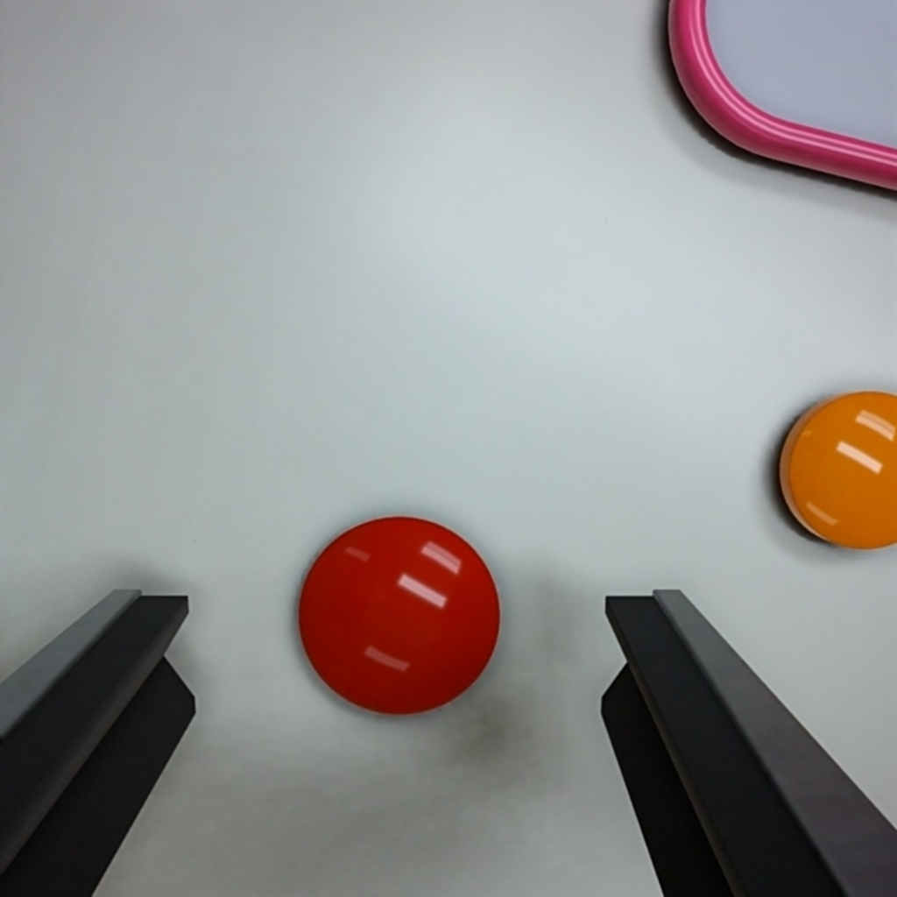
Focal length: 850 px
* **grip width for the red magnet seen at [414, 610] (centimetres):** 3.9
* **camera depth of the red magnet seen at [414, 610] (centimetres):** 15.8
